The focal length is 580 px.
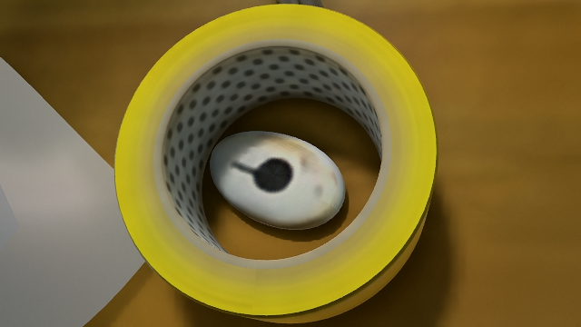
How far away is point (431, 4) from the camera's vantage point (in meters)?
0.259

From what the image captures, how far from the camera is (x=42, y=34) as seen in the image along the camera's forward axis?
288mm

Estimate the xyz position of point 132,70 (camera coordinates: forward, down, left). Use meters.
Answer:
(0.274, -0.044, 0.074)

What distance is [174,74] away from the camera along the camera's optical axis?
215 millimetres

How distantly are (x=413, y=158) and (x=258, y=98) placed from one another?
0.278 feet

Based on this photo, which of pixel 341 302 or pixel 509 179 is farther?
pixel 509 179

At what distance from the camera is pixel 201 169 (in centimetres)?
24.8

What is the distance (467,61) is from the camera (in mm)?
248

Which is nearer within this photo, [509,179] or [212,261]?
[212,261]

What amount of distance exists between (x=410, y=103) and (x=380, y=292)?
7.6 cm

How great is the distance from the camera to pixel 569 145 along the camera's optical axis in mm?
231

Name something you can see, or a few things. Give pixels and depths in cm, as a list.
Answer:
- yellow tape roll (178,104): 21.2 cm

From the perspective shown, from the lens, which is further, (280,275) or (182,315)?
(182,315)

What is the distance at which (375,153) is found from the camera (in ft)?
0.797

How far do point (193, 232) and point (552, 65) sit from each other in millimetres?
161

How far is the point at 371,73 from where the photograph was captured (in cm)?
20.2

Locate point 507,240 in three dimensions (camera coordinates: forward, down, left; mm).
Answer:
(224, 29, -83)

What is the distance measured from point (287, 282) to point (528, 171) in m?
0.111
